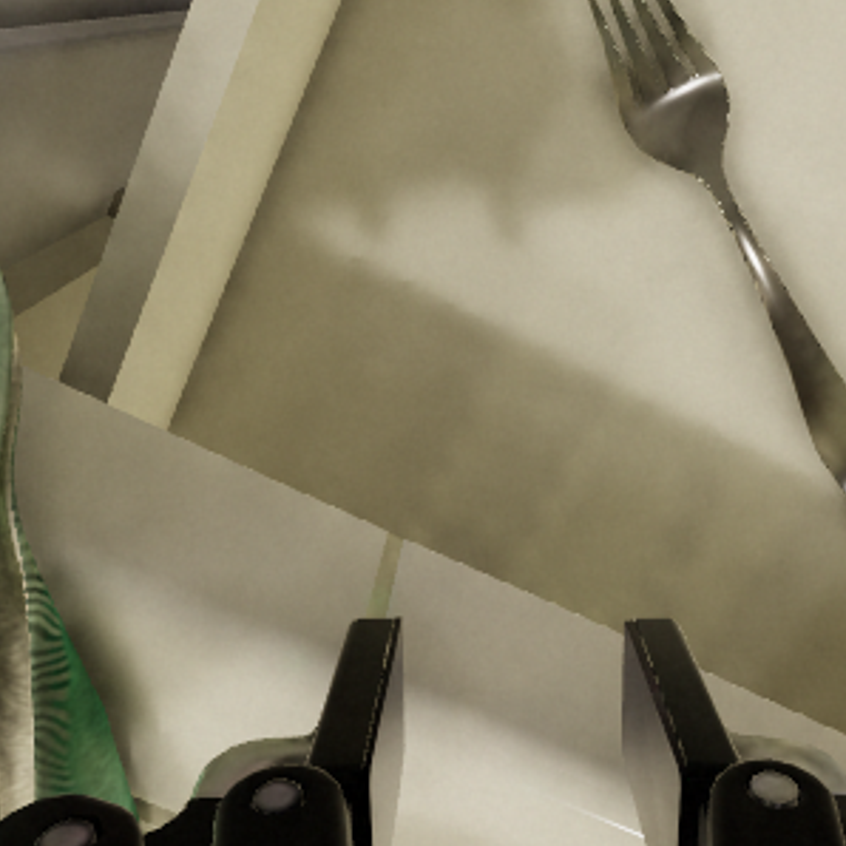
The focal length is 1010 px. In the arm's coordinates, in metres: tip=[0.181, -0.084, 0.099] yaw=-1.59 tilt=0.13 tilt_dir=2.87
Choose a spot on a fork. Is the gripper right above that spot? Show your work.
Fork: pixel (691, 123)
Where the gripper would land: (516, 305)
Gap right in the picture ~ 0.051 m
Gap up in the picture ~ 0.057 m
Picture right, in the arm's axes = (cos(yaw), sin(yaw)) = (cos(-1.59), sin(-1.59)) = (-0.019, -1.000)
Picture up, in the arm's axes = (-sin(yaw), cos(yaw)) = (1.000, -0.019)
Move = gap right * picture right + gap up * picture up = 0.051 * (-0.019, -1.000) + 0.057 * (1.000, -0.019) = (0.056, -0.052) m
New position = tip + move = (0.181, -0.084) + (0.056, -0.052) = (0.237, -0.136) m
Distance to move = sqrt(0.056**2 + (-0.052)**2) = 0.076 m
Lined up (within 0.02 m)? 0.076 >= 0.02, so no
